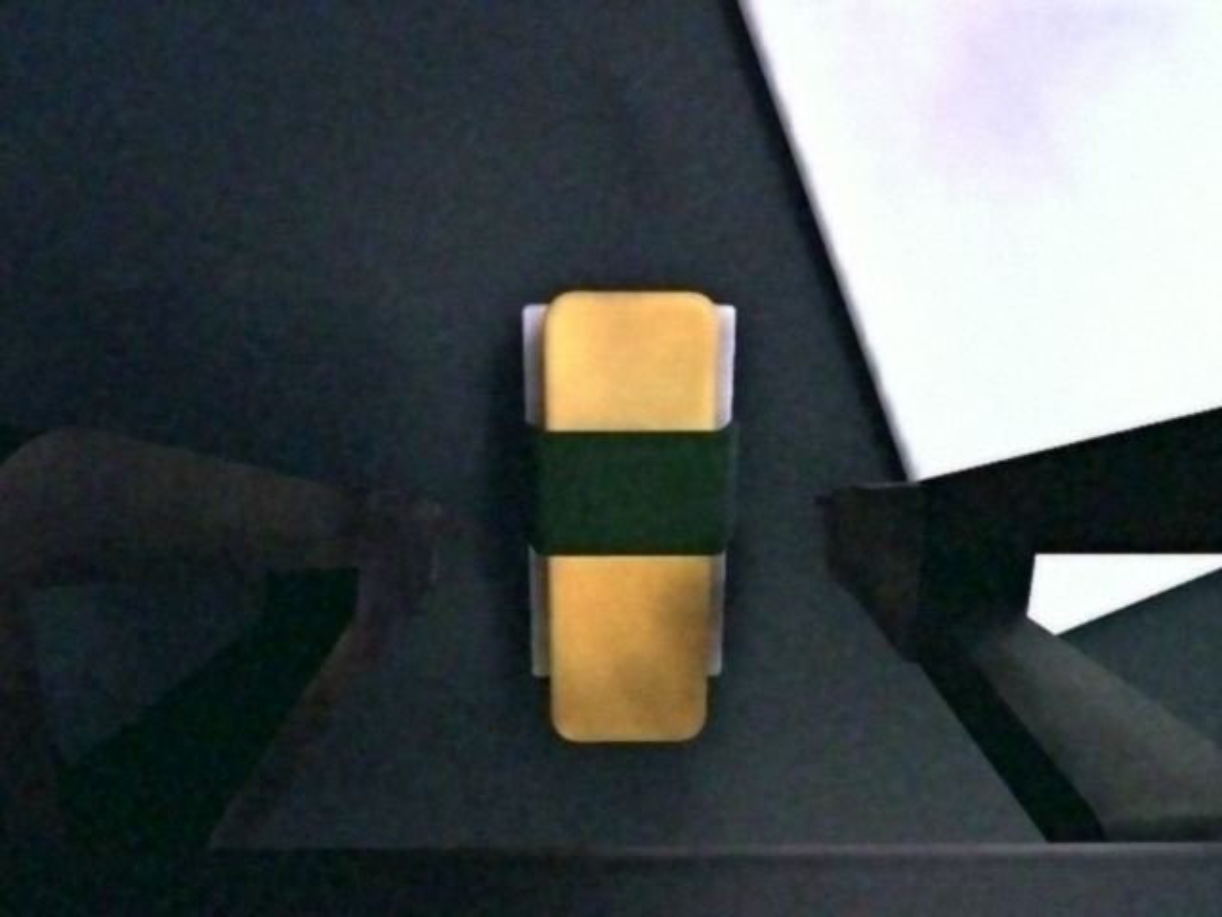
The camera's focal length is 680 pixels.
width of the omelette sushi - 36 millimeters
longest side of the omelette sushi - 77 millimeters
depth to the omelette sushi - 116 millimeters
